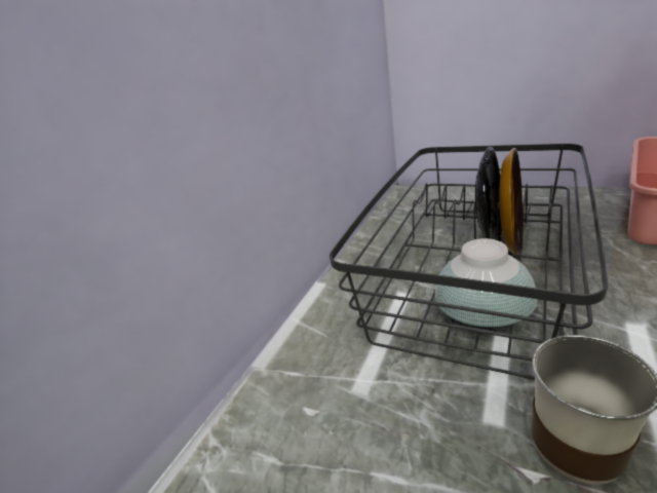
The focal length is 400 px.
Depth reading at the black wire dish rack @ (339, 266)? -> 407 millimetres
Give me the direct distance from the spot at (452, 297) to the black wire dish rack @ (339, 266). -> 132 millimetres
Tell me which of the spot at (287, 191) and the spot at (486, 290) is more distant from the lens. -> The spot at (287, 191)
